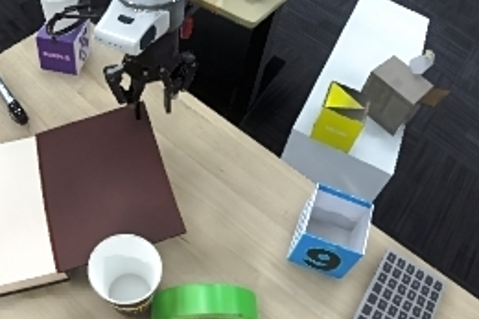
**width check, the yellow grey box @ (347, 126) vs 9.5 in: is it wider**
no

**Which is farther out, the green arch or the small keyboard?**
small keyboard

**Tell me how far into the scene the paper cup @ (139, 273) sits, measured from the camera. Measure in inches.**
22.9

